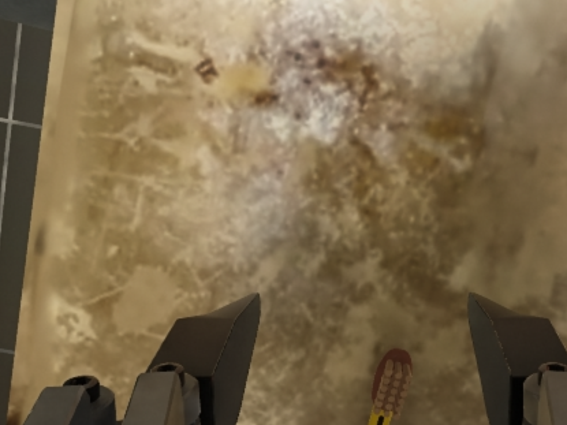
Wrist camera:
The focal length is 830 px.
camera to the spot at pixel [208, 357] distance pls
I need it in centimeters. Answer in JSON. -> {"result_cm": 15.3}
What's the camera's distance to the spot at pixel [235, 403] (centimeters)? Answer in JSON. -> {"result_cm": 17.0}
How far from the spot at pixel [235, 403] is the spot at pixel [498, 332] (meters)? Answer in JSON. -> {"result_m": 0.054}
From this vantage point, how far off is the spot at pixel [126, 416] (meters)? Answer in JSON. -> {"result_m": 0.116}
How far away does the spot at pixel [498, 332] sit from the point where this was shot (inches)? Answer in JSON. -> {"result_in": 6.2}
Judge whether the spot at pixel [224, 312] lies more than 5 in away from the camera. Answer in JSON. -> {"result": true}
